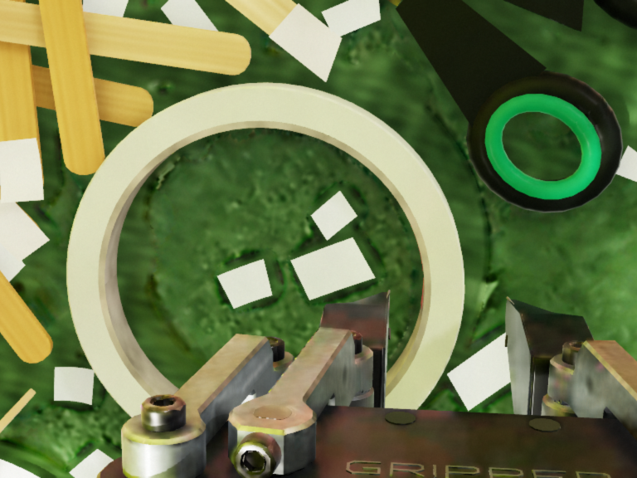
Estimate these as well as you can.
### Camera-to-white tape roll @ 323,113 range?
a: 46.6 cm b: 23.6 cm c: 92.0 cm d: 11.9 cm
b: 23.6 cm

### Camera-to-taped stick @ 279,20 range?
a: 46.6 cm b: 23.9 cm
b: 23.9 cm

### Camera-to-white scrap @ 82,390 range?
a: 100.2 cm b: 26.7 cm c: 51.7 cm
b: 26.7 cm

### Camera-to-pixel 33,398 range?
a: 26.9 cm b: 49.0 cm c: 161.5 cm d: 88.9 cm
a: 26.9 cm

### Camera-to-pixel 514,193 range?
a: 23.9 cm b: 15.5 cm
a: 23.9 cm

### Camera-to-pixel 230,59 range?
a: 13.8 cm b: 7.9 cm c: 24.1 cm
c: 24.1 cm

